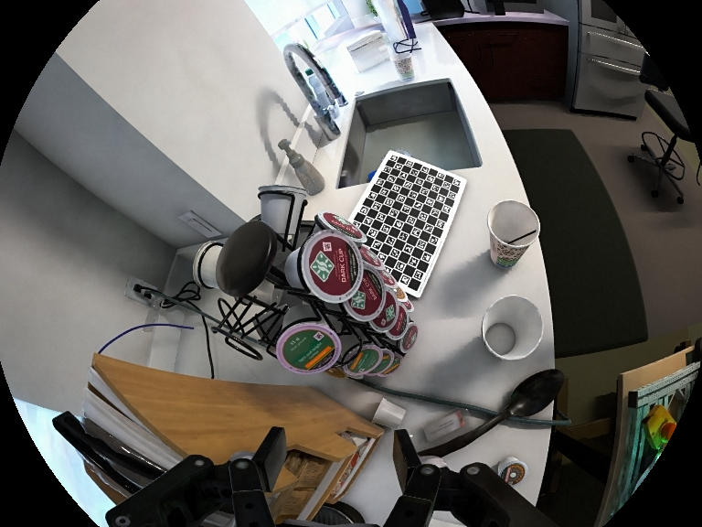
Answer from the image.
Please tell me the depth of the wooden organizer at (193,428) as seen from the camera.
Close to 150 mm.
I'd like the distance from the camera to the paper cup at (503,216).
Its depth is about 373 mm.
Tell me the distance between the coffee pod carousel at (251,247) and the wooden organizer at (193,428).
About 165 mm, straight-line.
If you measured from the camera, would point (191,231) or the coffee pod carousel at (251,247) be closer?
That's the coffee pod carousel at (251,247).
Give the depth of the black spoon at (542,382) relative to the camera.
Looks like 293 mm.
